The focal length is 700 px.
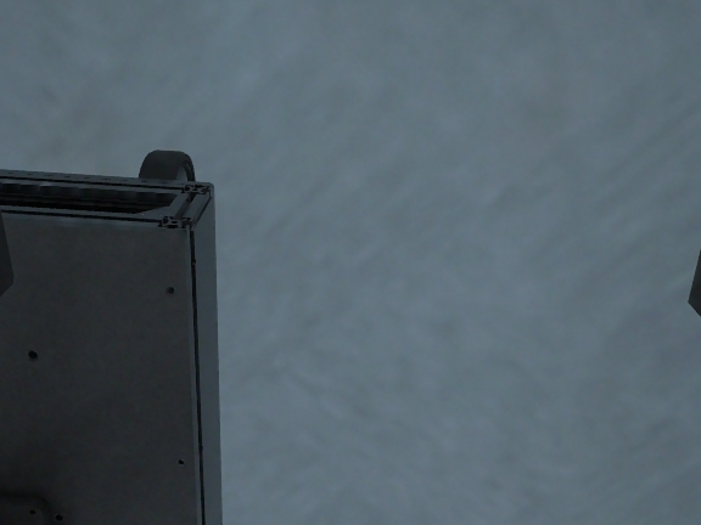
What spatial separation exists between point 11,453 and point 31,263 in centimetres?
23.8

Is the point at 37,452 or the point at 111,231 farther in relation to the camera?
the point at 37,452

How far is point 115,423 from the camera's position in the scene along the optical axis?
0.721 metres

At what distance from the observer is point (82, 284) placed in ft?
2.135

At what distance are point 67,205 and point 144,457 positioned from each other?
27.8 centimetres

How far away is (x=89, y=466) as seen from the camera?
2.451 feet

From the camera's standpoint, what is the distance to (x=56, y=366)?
692 millimetres

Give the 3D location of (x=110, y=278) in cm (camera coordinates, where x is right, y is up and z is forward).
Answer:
(-22.4, -1.5, 64.7)

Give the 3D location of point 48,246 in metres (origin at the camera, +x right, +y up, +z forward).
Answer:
(-0.276, 0.015, 0.634)

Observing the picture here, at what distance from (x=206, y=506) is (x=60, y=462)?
173 mm

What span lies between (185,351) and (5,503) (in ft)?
0.941

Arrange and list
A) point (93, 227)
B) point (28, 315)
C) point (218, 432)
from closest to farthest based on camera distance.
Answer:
point (93, 227)
point (28, 315)
point (218, 432)

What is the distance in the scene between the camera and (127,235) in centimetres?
62.8

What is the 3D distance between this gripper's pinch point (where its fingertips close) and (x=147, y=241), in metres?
0.577

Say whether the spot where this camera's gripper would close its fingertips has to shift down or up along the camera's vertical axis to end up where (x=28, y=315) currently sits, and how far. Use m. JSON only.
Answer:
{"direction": "down", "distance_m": 0.053}

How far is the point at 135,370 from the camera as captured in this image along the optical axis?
0.692m

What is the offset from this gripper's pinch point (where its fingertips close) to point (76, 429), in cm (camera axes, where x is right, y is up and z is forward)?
(-28.7, -17.7, 64.3)

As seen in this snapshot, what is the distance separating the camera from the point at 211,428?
0.812 meters

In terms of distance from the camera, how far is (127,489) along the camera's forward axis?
760 millimetres

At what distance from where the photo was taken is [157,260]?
0.638m

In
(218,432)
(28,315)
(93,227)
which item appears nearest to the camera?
(93,227)

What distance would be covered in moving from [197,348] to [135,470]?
0.162m

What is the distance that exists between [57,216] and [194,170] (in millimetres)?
341

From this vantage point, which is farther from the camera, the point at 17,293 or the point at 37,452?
the point at 37,452

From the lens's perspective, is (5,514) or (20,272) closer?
(20,272)

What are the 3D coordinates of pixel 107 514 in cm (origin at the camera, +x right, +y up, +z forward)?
(-27.2, -28.2, 77.7)
